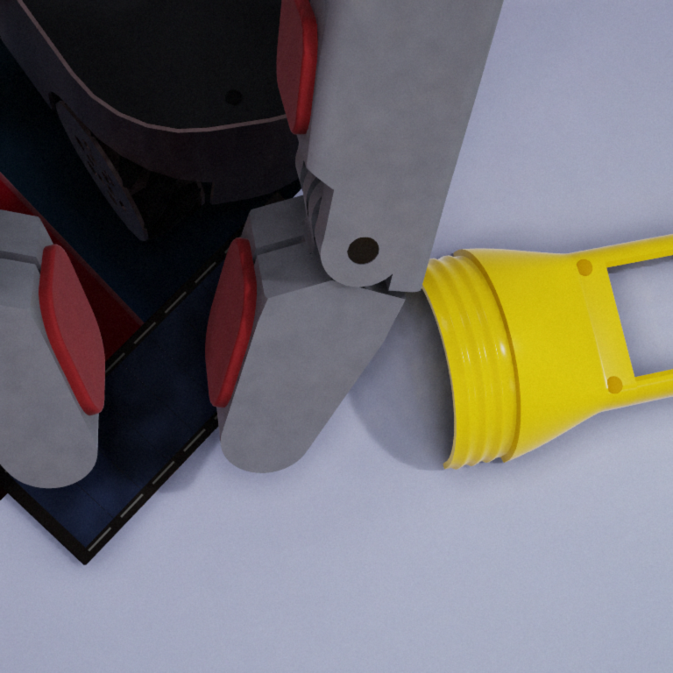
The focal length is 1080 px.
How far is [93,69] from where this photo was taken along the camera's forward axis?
30.68 inches

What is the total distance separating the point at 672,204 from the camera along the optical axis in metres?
0.29

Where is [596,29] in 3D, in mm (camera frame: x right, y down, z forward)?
(70, -83, 291)

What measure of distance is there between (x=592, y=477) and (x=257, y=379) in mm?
100

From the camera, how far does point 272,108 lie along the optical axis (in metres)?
0.80

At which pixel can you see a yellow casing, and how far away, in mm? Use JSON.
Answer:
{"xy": [510, 380], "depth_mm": 245}

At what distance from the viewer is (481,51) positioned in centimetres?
18.1

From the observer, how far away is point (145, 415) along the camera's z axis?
0.25 m

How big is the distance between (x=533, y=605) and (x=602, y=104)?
131 mm

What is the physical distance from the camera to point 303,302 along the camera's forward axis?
20.7 cm

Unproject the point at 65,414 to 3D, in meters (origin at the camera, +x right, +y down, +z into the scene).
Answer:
(-0.053, 0.015, 0.214)

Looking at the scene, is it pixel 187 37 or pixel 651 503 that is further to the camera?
pixel 187 37

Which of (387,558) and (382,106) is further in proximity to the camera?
(387,558)

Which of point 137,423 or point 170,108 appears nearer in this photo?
point 137,423

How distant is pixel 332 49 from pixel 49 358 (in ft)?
0.26

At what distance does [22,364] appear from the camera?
205 mm

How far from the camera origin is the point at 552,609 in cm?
26.3

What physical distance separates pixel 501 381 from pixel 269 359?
59 millimetres
